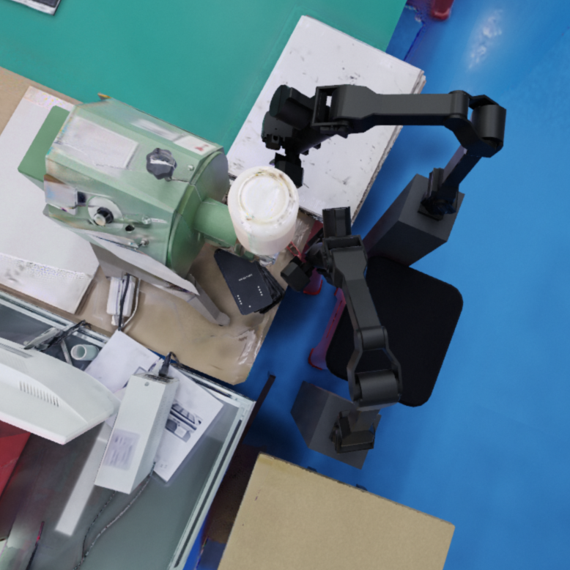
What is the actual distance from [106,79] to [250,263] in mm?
645

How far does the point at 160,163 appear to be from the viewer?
0.68 m

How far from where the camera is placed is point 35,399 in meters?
0.75

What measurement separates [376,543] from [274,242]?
2.736ft

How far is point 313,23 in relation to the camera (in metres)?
1.19

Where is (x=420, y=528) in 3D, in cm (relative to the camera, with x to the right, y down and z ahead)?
(33.6, 60.6, 106.6)

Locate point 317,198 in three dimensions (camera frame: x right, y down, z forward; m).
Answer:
(0.081, -0.210, 1.104)

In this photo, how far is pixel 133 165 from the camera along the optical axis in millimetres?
743

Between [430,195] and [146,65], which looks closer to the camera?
[430,195]

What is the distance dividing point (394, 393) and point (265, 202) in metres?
0.36

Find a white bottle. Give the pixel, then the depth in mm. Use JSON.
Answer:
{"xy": [274, 204], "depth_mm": 627}

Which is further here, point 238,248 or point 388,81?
point 388,81

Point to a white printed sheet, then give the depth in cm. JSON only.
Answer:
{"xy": [183, 418], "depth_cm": 102.6}

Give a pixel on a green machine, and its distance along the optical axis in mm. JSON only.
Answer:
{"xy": [91, 167], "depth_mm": 739}

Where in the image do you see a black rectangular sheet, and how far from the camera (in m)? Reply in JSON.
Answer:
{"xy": [242, 289], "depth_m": 0.977}

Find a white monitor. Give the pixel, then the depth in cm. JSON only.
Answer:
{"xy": [11, 374], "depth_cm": 76.9}

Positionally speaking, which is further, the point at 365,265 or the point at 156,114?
the point at 156,114

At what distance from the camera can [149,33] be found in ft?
3.99

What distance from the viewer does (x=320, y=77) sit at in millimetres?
1161

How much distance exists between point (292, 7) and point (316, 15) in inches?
2.69

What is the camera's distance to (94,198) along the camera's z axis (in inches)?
29.84

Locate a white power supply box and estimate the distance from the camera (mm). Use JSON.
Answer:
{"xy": [139, 397], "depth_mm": 876}

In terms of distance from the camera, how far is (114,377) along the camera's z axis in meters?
1.03
